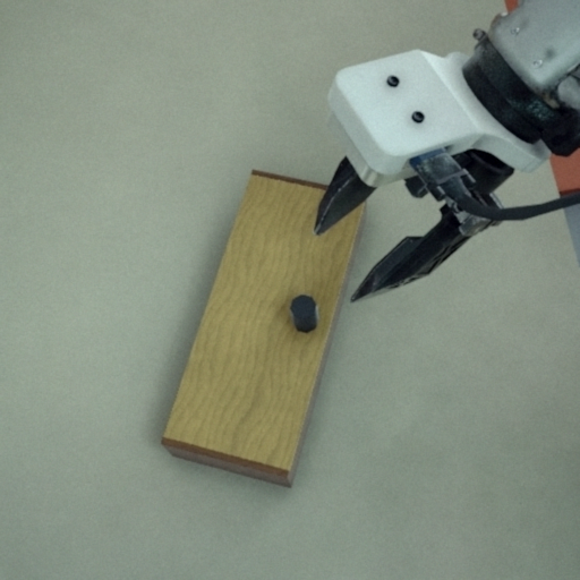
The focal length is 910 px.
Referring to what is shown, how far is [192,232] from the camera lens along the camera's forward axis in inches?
22.86

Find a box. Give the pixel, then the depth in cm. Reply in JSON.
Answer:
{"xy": [253, 412], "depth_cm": 49.8}

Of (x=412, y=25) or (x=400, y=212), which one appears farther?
(x=412, y=25)

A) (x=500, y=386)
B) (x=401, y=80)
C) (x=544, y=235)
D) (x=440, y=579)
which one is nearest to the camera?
(x=401, y=80)

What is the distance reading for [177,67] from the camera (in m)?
0.63

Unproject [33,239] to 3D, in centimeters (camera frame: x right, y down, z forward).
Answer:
(-16.6, -3.3, 58.7)

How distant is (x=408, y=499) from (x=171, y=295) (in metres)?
0.19

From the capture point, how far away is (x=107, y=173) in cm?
60.2

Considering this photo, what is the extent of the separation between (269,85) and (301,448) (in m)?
0.25

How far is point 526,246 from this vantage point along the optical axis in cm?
56.1

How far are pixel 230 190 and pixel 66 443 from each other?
18.9 cm

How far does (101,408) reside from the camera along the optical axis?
0.54 meters

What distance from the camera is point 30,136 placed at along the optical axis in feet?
2.03

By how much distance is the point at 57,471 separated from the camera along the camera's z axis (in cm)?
52.8

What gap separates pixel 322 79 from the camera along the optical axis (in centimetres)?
61.8

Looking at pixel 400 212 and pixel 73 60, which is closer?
pixel 400 212

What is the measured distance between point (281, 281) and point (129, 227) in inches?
4.72

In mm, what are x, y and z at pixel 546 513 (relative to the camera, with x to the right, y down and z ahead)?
(141, 123, 499)
